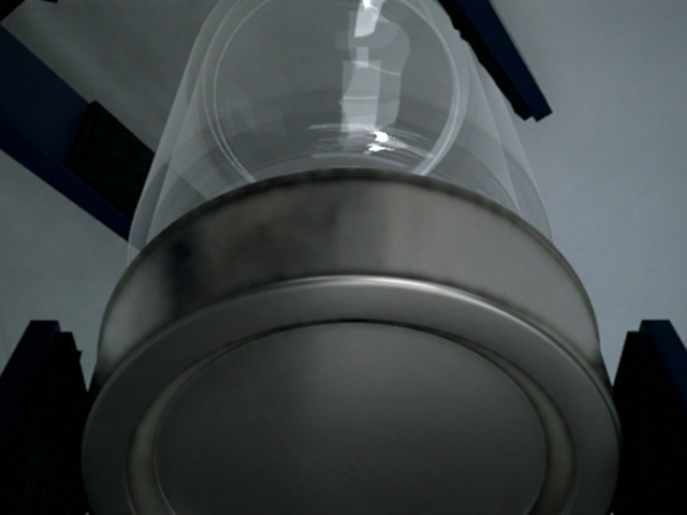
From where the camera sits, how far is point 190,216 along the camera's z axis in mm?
105

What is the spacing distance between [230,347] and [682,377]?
0.055 m

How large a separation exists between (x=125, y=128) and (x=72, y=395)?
95 millimetres

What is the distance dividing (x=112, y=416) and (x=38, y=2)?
134 mm

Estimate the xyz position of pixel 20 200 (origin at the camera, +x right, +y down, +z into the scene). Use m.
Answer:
(-0.089, -0.016, 0.228)

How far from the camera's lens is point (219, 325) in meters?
0.091

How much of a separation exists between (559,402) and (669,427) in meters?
0.013

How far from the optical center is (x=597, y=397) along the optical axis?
97 millimetres

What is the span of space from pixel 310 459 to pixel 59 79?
114 millimetres

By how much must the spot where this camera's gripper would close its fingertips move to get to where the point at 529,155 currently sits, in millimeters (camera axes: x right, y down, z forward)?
(49, -47, 104)

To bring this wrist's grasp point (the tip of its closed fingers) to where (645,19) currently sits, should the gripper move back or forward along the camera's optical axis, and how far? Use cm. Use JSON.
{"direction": "forward", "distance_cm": 8.3}

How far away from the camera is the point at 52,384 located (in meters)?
0.102

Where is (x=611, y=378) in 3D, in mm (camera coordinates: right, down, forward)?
(86, 39, 268)

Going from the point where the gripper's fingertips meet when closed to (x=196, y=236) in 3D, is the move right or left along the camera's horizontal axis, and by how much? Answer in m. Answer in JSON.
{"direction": "left", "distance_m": 0.019}

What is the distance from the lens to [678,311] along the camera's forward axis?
0.828 feet

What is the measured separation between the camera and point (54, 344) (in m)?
0.107

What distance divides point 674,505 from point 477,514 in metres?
0.029

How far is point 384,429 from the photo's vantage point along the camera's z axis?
4.16 inches

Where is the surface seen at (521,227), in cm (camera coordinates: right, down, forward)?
(2.3, -0.4, 10.6)

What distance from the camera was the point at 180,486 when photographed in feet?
0.365

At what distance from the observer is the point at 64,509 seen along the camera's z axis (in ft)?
0.346

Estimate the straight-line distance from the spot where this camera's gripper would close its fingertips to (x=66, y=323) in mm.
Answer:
160
